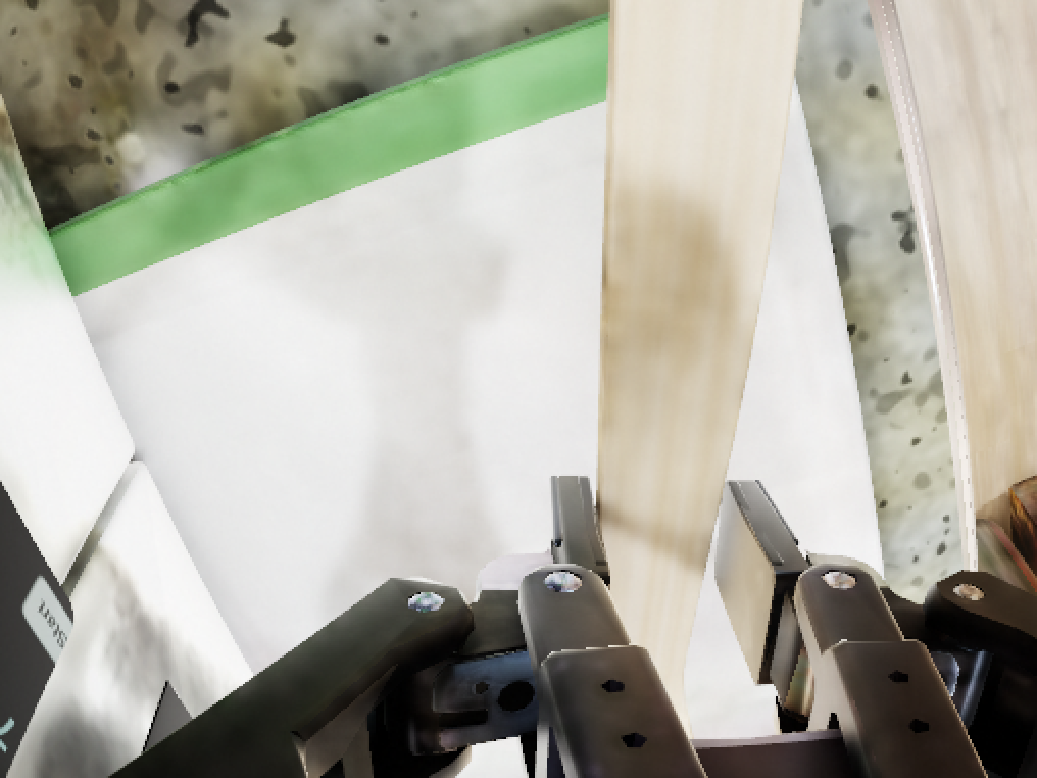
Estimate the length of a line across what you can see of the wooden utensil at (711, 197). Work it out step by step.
Actual size ≈ 2.6 cm
Edges: (604, 191), (777, 201)
Size in pixels = √((777 - 604)² + (201 - 191)²) = 173 px
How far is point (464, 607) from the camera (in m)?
0.11
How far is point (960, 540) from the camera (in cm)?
26.2
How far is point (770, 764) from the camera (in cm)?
8.5
